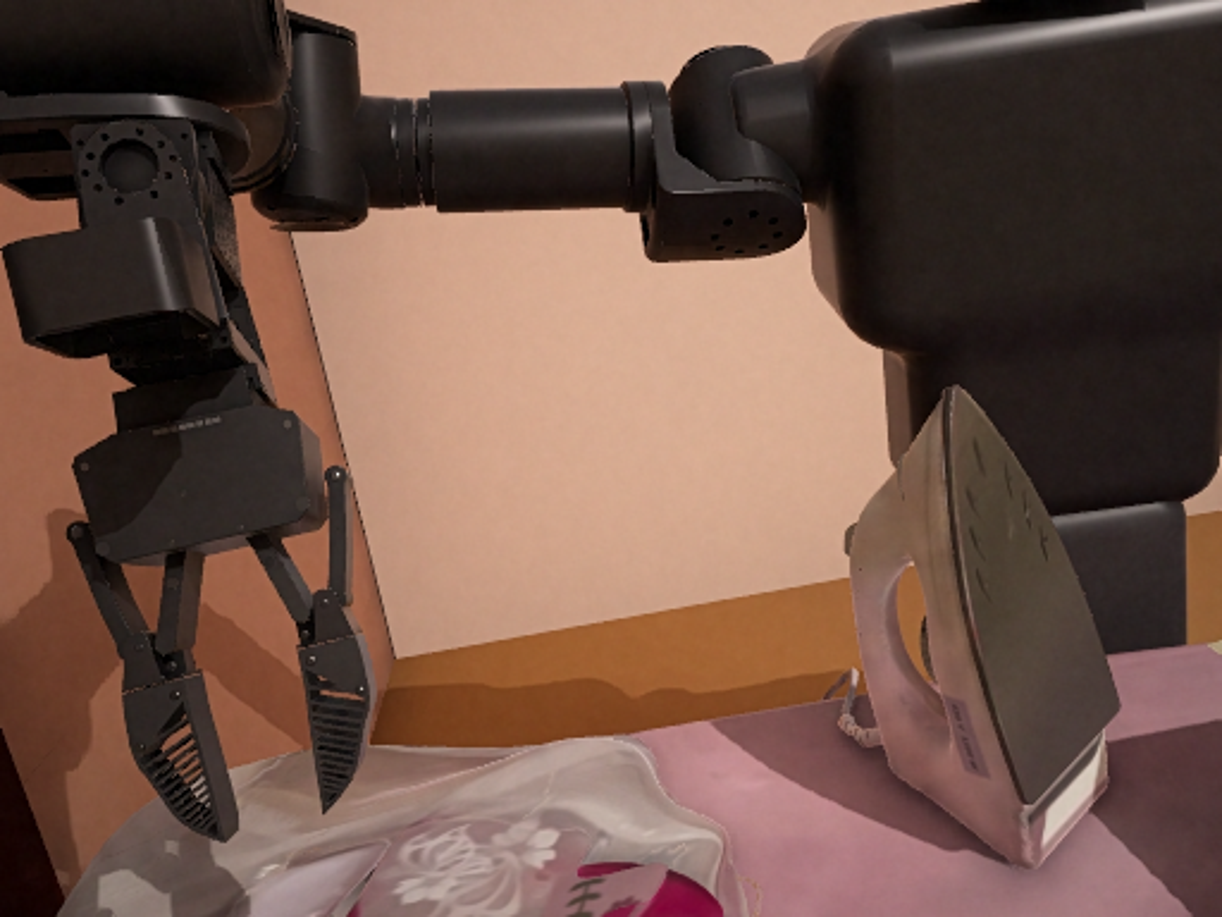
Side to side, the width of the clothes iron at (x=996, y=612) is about 17.9 centimetres.
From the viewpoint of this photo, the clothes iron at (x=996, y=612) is 52.9 centimetres away.
